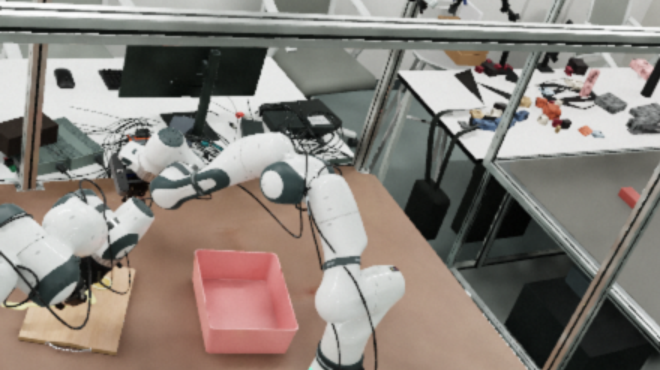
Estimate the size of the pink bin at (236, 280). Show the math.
Actual span ~ 25.7 cm
Edges: (196, 301), (290, 301)
Span in the image = 290 - 196 = 94 px
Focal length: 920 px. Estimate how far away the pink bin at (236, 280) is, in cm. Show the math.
Distance from the camera = focal length * actual span / span in the image = 920 * 25.7 / 94 = 251.5 cm
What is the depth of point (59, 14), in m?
1.212
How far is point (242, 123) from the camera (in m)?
3.365
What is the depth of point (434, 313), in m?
2.877
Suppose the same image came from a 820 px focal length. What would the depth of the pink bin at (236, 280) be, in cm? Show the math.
Distance from the camera = focal length * actual span / span in the image = 820 * 25.7 / 94 = 224.2 cm
